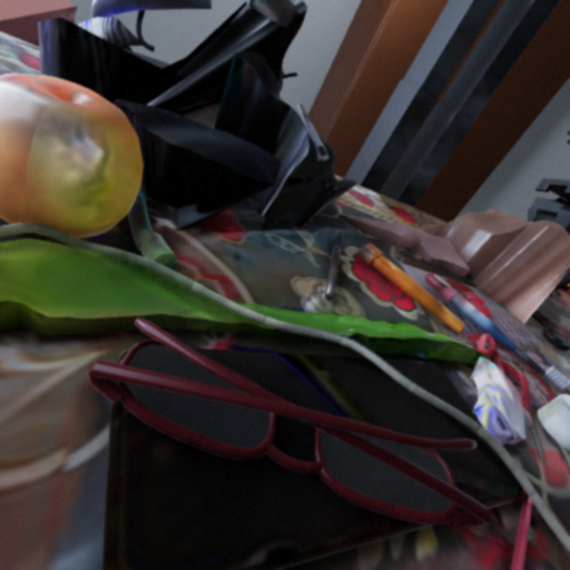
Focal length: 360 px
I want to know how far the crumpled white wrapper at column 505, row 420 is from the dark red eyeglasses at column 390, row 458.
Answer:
118 mm
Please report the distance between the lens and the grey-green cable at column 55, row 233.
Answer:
147 mm
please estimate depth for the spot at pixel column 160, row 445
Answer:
104 mm
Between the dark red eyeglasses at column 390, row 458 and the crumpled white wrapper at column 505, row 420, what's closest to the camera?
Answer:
The dark red eyeglasses
